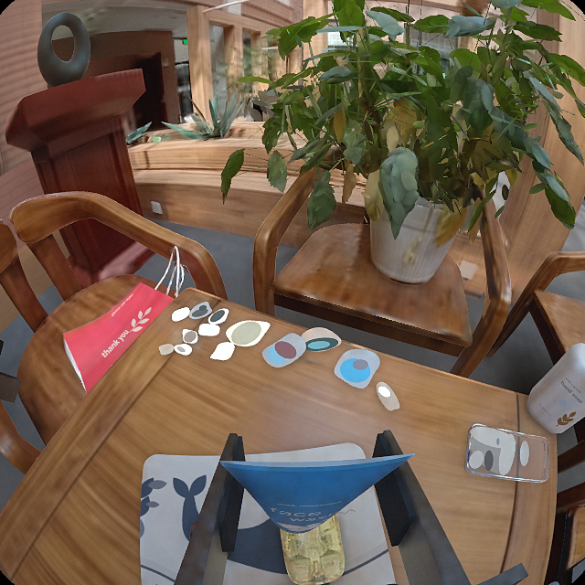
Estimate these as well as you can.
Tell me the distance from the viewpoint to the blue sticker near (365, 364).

14.7 inches

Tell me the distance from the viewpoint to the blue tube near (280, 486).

3.6 inches

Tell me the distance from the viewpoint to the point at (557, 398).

9.2 inches

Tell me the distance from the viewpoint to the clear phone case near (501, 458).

9.4 inches

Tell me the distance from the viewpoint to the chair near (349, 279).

31.7 inches

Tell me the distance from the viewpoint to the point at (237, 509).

3.7 inches

